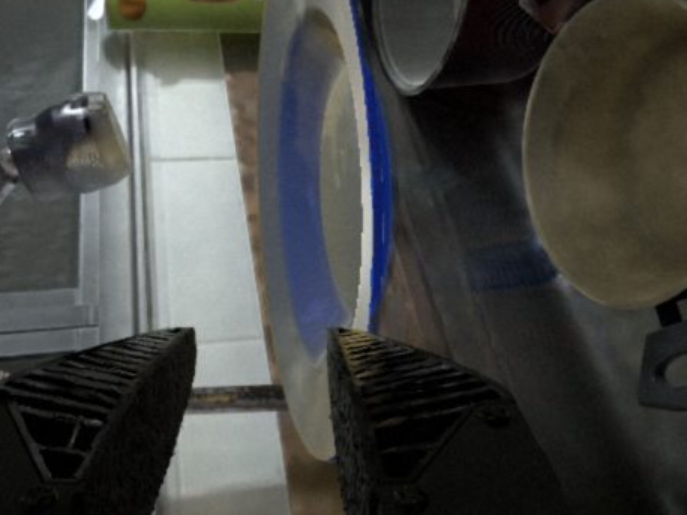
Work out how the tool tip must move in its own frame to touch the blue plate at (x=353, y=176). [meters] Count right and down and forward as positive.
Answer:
[0.032, -0.011, 0.149]
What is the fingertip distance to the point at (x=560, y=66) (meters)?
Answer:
0.327
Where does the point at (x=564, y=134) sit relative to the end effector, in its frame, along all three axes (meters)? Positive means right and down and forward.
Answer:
[0.181, -0.012, 0.287]
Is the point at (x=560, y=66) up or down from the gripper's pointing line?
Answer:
up
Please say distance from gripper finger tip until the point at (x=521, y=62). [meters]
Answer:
0.421
